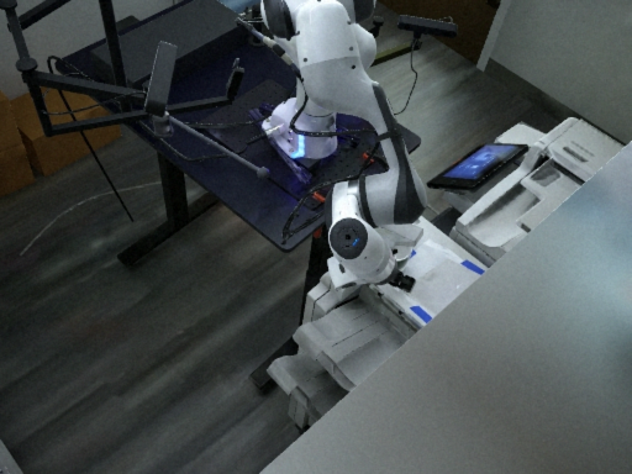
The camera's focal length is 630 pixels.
- Need the farther of pixel (214, 361) and pixel (486, 415) from the camera.
- Pixel (214, 361)
- Please identify which of pixel (259, 454) and pixel (514, 333) is nearest the camera.
- Pixel (514, 333)
- Hey, which is nearer the camera, pixel (596, 414) or pixel (221, 32)?
- Pixel (596, 414)
- What's the straight distance from pixel (214, 361) over to pixel (514, 333) (feet)?
- 6.7 feet
